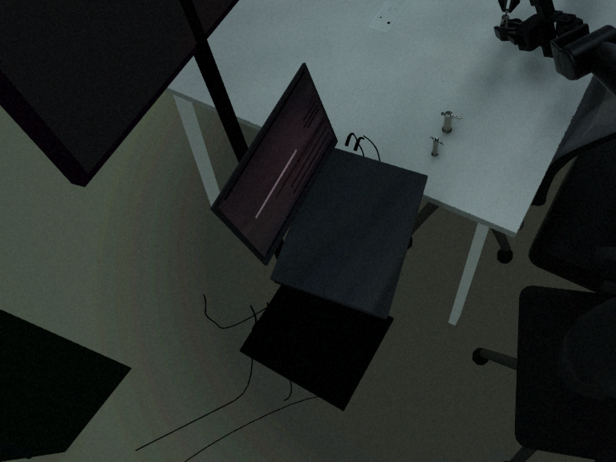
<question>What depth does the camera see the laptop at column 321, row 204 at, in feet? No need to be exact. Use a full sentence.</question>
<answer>Relative to the camera, the laptop at column 321, row 204 sits at a depth of 4 ft.</answer>
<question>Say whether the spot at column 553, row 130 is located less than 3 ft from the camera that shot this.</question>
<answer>no</answer>
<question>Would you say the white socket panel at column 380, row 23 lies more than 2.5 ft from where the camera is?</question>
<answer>yes</answer>
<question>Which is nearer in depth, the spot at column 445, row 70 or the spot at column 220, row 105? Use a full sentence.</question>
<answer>Comparing the spot at column 445, row 70 and the spot at column 220, row 105, the smaller distance from the camera belongs to the spot at column 220, row 105.</answer>
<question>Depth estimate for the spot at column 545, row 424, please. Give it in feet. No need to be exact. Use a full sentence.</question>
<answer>The image puts the spot at column 545, row 424 at a depth of 5 ft.</answer>
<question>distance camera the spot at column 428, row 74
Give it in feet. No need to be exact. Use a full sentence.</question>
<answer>The depth at the spot at column 428, row 74 is 5 ft.</answer>
